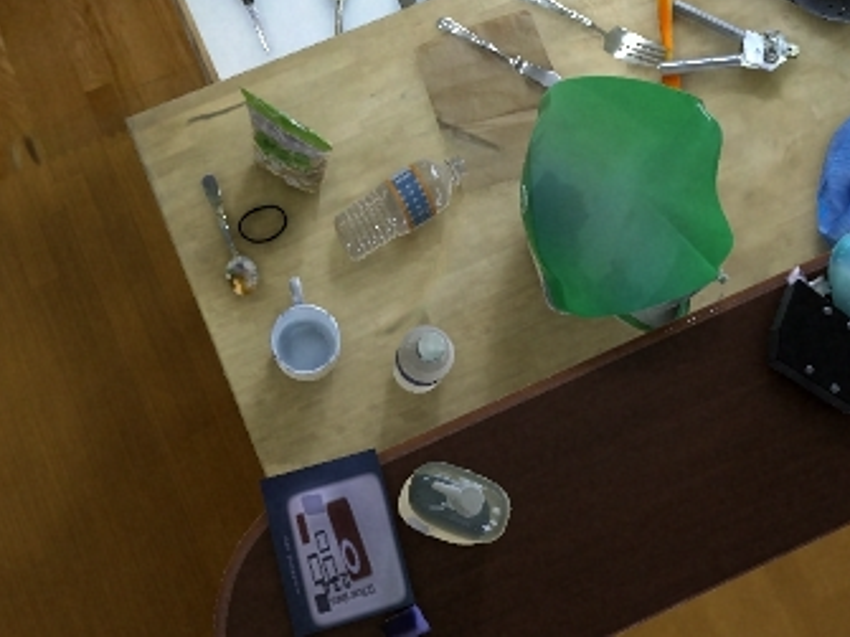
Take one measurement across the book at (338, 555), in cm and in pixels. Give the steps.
Physical size ≈ 16.6 cm
Opposite edges: (315, 464), (356, 621)
Size in the image = √((356 − 315)² + (621 − 464)²) = 162 px
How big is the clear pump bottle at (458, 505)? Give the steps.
Physical size ≈ 10.2 cm
Opposite edges: (403, 487), (507, 522)
Size in the image = √((507 − 403)² + (522 − 487)²) = 110 px
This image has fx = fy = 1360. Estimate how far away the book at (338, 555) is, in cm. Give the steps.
Distance = focal length × physical size / size in the image = 1360 × 16.6 / 162 = 139.4 cm
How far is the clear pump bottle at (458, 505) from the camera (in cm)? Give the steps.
Distance = focal length × physical size / size in the image = 1360 × 10.2 / 110 = 126.1 cm
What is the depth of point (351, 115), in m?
1.759
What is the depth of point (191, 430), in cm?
252.7
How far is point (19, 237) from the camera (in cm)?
263.2
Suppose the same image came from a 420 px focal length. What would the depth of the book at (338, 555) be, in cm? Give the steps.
Distance = focal length × physical size / size in the image = 420 × 16.6 / 162 = 43.0 cm
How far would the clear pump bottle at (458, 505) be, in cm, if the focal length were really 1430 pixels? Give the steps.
Distance = focal length × physical size / size in the image = 1430 × 10.2 / 110 = 132.6 cm
